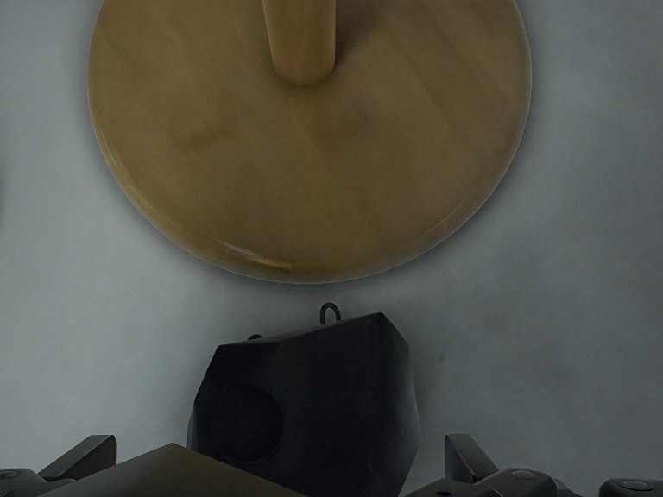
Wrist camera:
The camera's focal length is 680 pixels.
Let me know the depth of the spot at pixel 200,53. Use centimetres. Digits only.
25

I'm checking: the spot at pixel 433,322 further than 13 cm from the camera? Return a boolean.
true

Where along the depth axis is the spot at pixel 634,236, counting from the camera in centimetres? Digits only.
24

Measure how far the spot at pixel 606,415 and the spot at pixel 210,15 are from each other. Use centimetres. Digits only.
20

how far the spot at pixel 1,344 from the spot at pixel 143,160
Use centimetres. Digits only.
8

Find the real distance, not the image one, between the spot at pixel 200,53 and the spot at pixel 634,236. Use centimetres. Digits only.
17

